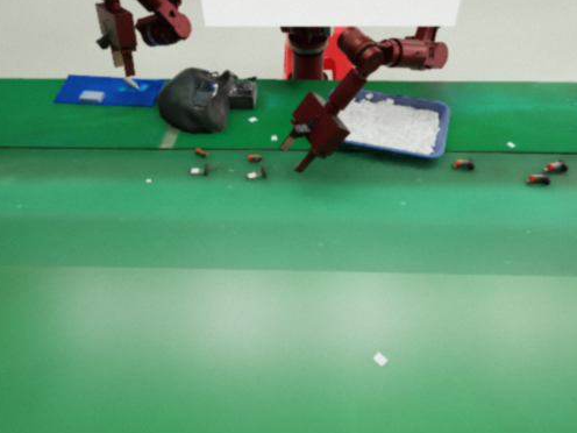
<question>Distance, the blue tray near (440, 109) to the black bag near (192, 119)?</question>
<answer>Roughly 691mm</answer>
<question>Is the blue mat near (143, 97) farther from the camera than point (505, 336), or is it the other way around?</question>
<answer>The blue mat near (143, 97)</answer>
<question>Estimate depth: point (66, 185).</question>
<answer>Roughly 1217mm</answer>
<question>Find the distance between the blue tray near (440, 109) and the camera.</question>
<answer>Roughly 1370mm</answer>
<question>Distance of the black bag near (192, 119) from the lens?</question>
<answer>Roughly 1336mm</answer>
<question>what is distance between point (327, 313) and the blue mat near (143, 97)</question>
<answer>Roughly 920mm</answer>
